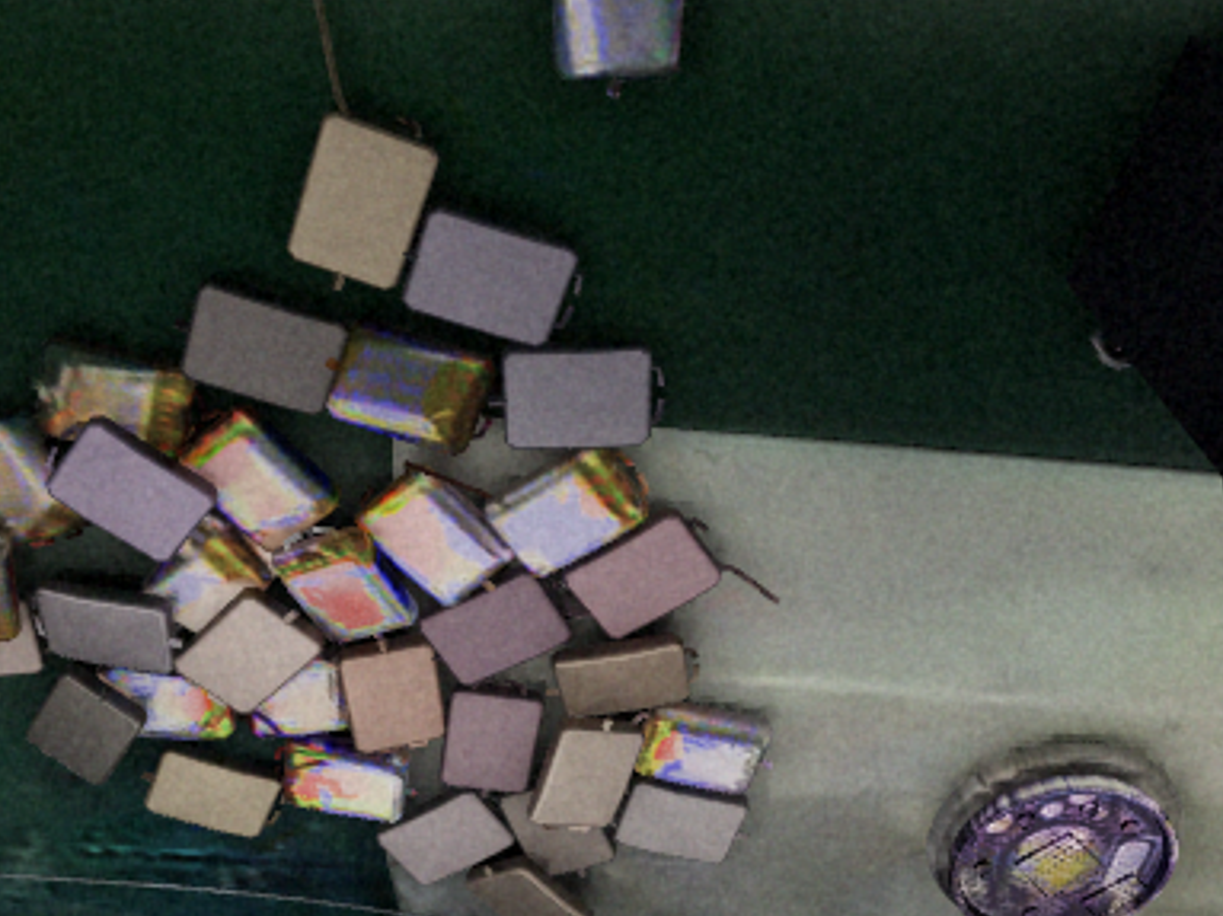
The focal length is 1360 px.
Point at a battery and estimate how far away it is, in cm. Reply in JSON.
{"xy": [585, 509], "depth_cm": 22.7}
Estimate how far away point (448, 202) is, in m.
0.202
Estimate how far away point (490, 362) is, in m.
0.215
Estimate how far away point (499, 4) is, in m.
0.188
